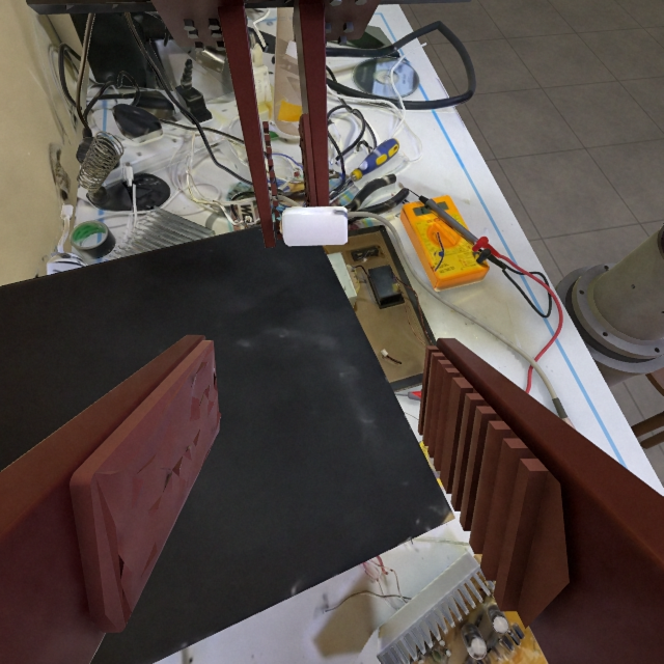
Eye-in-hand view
Between the small white block near (325, 228) and the grey probe near (431, 203), how far is it, in centimeters? Just the number.
Answer: 41.1
Of the two, the tape roll near (78, 236) and the blue yellow screwdriver near (390, 148), which is closest to the camera?
Answer: tape roll
Tell me if the grey probe near (431, 203) is farther away than the small white block near (325, 228). Reply YES or NO.
Answer: YES.
What's the distance between the blue yellow screwdriver near (390, 148) and the soldering iron stand near (116, 194), in centimeters? Just the number.
Answer: 39.7
